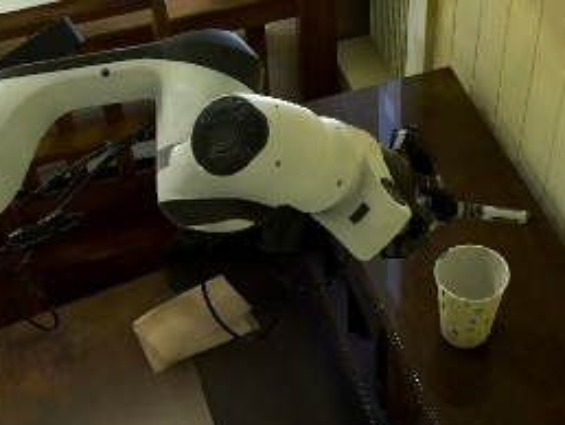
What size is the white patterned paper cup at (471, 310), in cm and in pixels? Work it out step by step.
Physical span ≈ 12.9 cm
Edges: (471, 245), (471, 348)
Span in the image = 348 - 245 = 103 px
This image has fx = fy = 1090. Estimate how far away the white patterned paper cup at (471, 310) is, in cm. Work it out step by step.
Distance from the camera = focal length · physical span / span in the image = 1090 · 12.9 / 103 = 136.5 cm
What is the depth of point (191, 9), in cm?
205.2
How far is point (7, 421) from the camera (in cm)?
170.6
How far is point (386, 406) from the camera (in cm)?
157.8
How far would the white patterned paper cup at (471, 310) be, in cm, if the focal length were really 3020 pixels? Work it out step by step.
Distance from the camera = focal length · physical span / span in the image = 3020 · 12.9 / 103 = 378.2 cm
